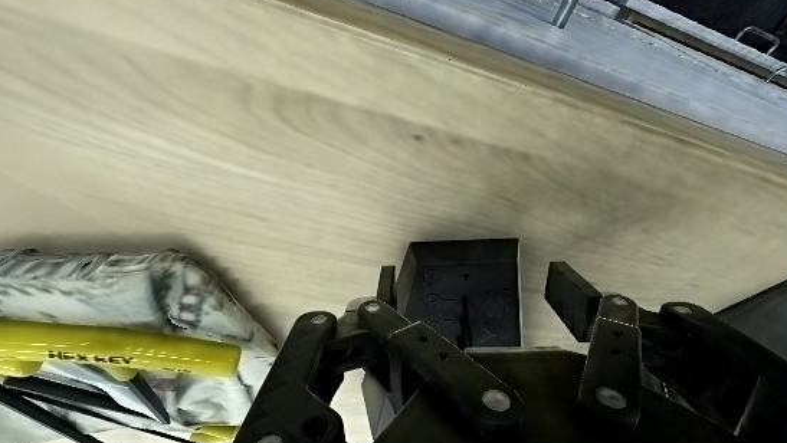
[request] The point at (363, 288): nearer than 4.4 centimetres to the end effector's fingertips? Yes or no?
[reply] No.
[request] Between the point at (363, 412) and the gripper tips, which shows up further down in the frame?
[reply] The point at (363, 412).
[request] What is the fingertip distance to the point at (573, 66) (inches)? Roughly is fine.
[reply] 4 inches.
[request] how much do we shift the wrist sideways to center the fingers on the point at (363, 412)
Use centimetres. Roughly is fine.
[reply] 8 centimetres left.
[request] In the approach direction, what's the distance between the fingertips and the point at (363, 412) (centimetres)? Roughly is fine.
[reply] 12 centimetres.
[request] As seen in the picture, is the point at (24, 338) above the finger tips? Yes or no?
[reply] No.
